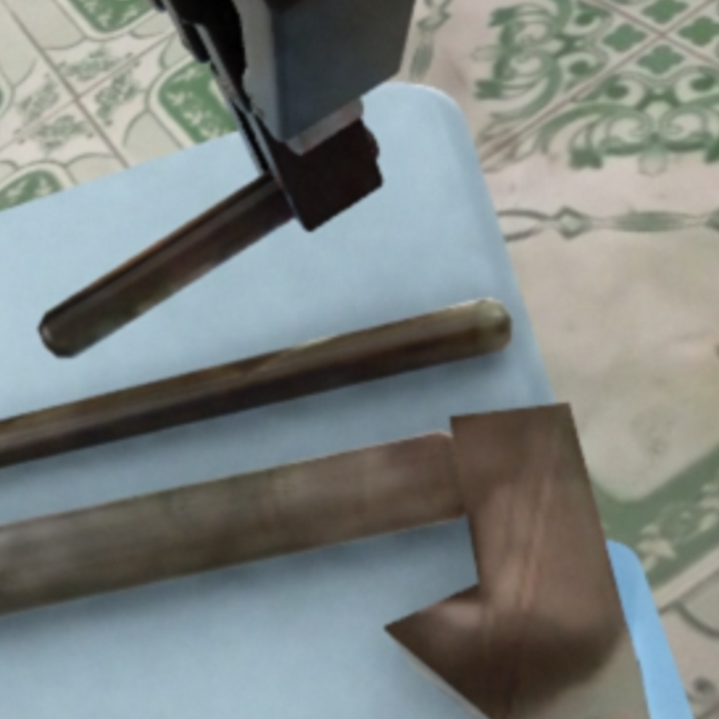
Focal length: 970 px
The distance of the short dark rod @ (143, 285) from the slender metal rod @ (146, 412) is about 6 cm.
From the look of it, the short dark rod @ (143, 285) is 22 cm from the camera.
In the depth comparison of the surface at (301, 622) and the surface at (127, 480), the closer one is the surface at (301, 622).
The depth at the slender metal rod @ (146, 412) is 27 cm.
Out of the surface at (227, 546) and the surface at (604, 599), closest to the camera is the surface at (604, 599).
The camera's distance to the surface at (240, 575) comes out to 25 cm.
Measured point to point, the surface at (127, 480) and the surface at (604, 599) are 14 cm apart.
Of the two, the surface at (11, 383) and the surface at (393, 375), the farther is the surface at (11, 383).
